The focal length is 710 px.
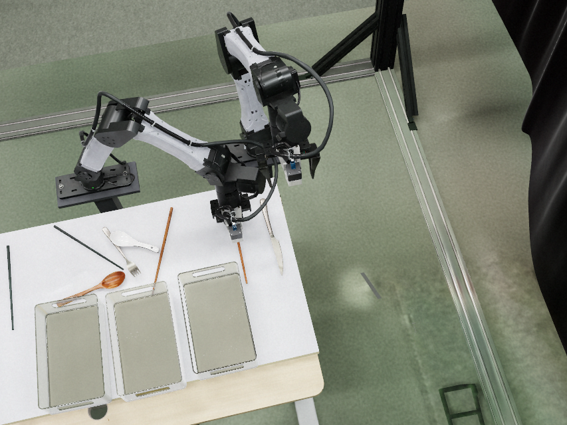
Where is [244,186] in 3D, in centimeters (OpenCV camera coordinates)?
(-9.4, -6.4, 173.9)

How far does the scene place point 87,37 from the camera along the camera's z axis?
304.3cm

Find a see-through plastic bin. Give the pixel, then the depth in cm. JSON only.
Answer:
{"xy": [149, 322], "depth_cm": 179.8}

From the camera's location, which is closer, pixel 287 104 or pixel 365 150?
pixel 287 104

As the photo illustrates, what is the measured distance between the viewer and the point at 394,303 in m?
2.477

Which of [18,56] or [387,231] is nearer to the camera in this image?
[387,231]

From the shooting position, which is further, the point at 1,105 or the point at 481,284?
the point at 1,105

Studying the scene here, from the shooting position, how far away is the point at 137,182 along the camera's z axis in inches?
77.88

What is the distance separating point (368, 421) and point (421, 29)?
1.659 m

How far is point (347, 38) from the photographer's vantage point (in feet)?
9.068

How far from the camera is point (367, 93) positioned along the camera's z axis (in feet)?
9.447

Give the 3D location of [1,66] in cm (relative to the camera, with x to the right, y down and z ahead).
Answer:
(-116.8, -60.8, 298.3)

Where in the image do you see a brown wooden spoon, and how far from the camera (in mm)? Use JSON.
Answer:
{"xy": [108, 282], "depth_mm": 1849}

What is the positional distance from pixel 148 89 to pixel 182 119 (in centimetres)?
20.8

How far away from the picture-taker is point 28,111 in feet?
9.412

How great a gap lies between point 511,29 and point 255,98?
1652 millimetres

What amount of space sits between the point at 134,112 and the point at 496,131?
5.523 ft

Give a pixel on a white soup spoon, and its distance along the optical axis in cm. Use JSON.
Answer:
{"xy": [121, 236], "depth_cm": 190.2}

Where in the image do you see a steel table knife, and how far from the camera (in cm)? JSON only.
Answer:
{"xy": [278, 257], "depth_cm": 186.2}

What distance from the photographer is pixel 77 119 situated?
282.5cm

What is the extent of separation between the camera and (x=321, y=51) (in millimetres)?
2979
